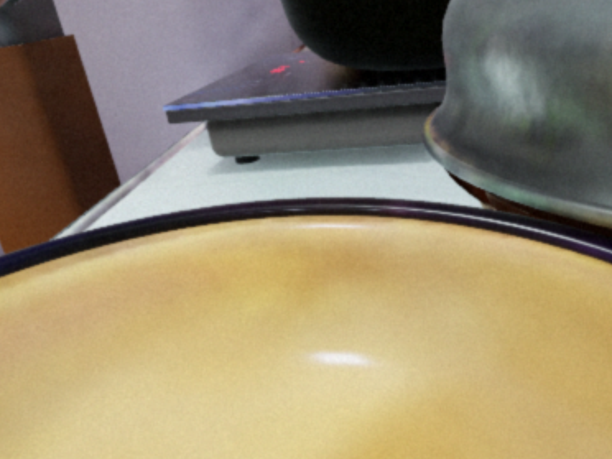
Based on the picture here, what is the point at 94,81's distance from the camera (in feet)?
5.626

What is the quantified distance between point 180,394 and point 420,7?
32.1 cm

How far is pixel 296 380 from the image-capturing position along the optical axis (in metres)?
0.146

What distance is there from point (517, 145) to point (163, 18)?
1.645 metres

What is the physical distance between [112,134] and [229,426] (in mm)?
1771

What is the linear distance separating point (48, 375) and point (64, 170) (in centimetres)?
66.6

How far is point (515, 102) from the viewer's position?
0.437 feet

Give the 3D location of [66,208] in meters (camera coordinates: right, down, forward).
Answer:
(-0.320, -0.028, 0.756)

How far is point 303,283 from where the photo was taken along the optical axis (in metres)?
0.147

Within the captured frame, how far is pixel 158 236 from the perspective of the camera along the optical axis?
0.466 ft

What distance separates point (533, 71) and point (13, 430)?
5.78 inches

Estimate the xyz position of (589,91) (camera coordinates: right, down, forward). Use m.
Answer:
(0.059, -0.029, 0.111)

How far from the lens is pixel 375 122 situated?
1.479ft

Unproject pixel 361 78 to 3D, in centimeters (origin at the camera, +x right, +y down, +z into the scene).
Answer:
(4.7, -12.6, 46.2)

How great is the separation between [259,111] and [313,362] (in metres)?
0.332

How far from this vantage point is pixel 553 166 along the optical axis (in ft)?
0.397

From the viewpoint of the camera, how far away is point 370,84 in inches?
16.85

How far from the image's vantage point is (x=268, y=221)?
0.470 feet
